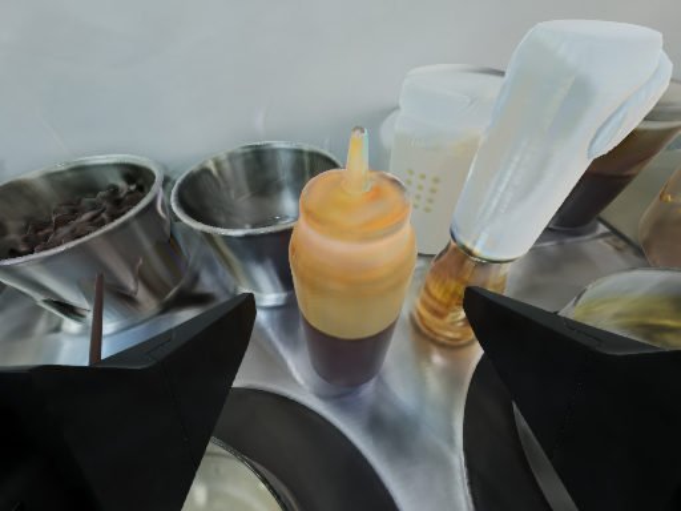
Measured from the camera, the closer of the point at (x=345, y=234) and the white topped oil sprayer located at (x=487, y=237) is the point at (x=345, y=234).
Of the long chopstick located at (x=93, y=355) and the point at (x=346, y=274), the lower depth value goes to the point at (x=346, y=274).
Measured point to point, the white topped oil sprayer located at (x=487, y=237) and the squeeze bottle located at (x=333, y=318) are 102 millimetres apart.
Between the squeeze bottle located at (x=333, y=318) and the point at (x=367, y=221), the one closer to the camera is the point at (x=367, y=221).
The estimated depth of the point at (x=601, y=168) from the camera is 284 millimetres.
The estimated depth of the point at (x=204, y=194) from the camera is 279 millimetres.
